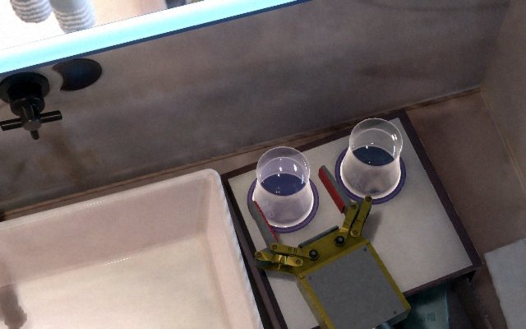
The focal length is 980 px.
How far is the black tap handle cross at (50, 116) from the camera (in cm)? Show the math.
Real span: about 2.3 cm
Edge pixels: (40, 118), (61, 114)
Span in pixels = sqrt((61 - 40)^2 + (118 - 114)^2) = 21 px
Distance from the camera = focal length * real span / span in pixels = 980 * 2.3 / 21 = 107.3 cm
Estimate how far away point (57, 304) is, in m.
1.212
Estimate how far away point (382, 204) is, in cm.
121.2
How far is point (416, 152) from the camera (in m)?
1.243
